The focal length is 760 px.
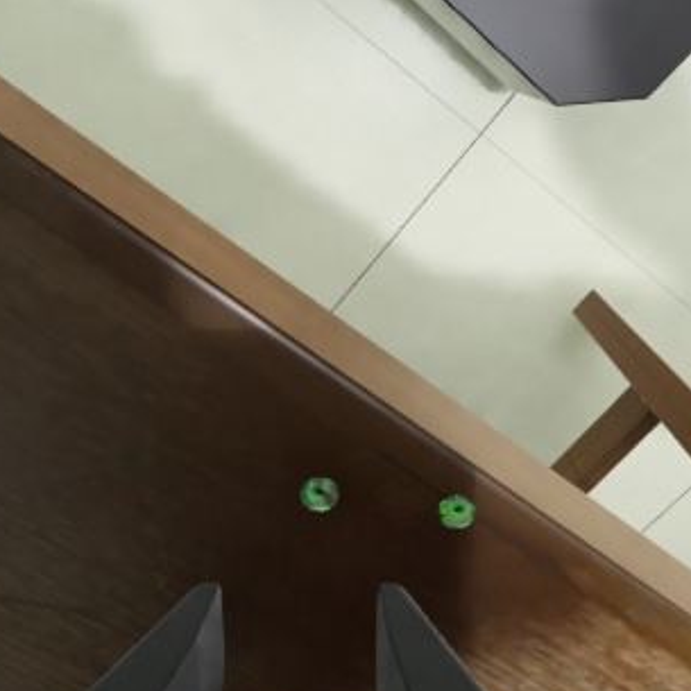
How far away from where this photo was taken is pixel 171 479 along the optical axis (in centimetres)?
12.3

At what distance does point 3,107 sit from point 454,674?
97 mm

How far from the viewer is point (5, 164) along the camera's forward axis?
0.103 meters

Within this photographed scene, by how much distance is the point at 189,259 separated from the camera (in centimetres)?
11.2

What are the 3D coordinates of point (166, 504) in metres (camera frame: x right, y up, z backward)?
(-0.029, -0.025, -0.125)

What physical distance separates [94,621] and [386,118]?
0.896 m

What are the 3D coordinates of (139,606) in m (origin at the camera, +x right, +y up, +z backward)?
(-0.035, -0.044, -0.133)

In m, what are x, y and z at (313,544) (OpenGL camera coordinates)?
(-0.005, -0.032, -0.128)

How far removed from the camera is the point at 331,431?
12.0 centimetres

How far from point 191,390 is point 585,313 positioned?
974mm

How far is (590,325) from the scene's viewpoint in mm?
1000

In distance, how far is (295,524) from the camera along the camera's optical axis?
12.7 centimetres

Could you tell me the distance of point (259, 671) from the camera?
0.455 ft

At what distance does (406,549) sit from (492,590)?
17mm

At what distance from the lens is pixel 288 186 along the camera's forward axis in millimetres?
992

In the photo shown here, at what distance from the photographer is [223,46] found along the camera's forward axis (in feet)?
3.020
